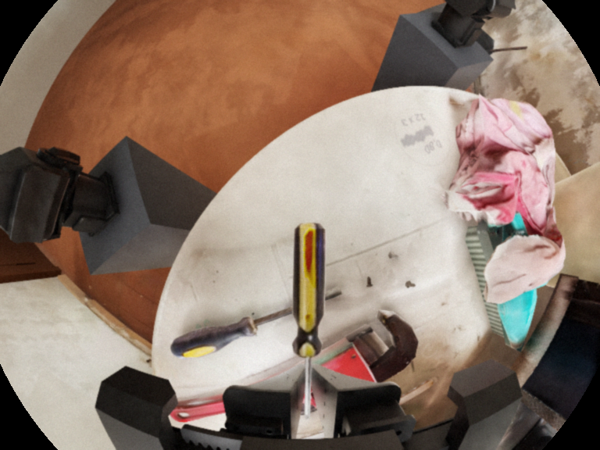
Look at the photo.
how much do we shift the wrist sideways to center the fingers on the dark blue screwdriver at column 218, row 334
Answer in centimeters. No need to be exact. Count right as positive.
-8
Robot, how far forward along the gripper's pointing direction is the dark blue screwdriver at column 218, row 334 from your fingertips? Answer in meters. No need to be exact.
0.04
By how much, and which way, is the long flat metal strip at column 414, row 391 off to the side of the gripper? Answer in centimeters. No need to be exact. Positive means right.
+12
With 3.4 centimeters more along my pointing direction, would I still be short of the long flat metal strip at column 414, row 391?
yes
